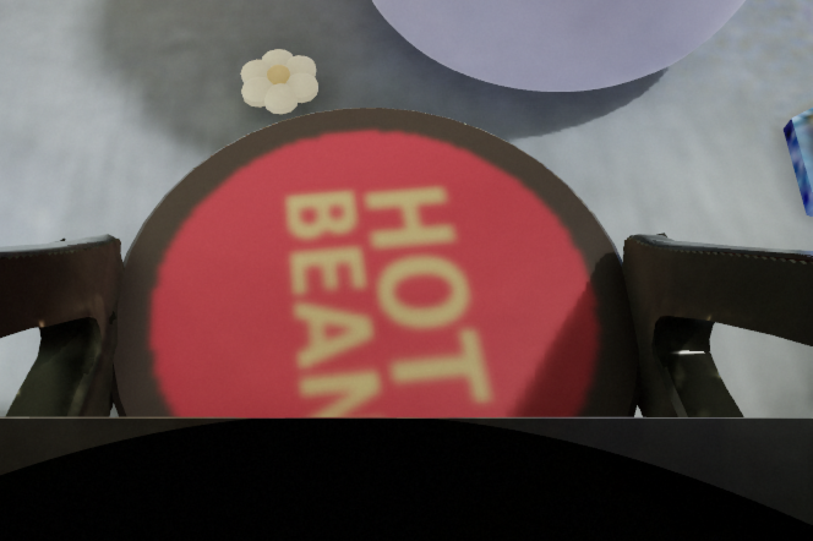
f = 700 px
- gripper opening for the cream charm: 1.9 cm
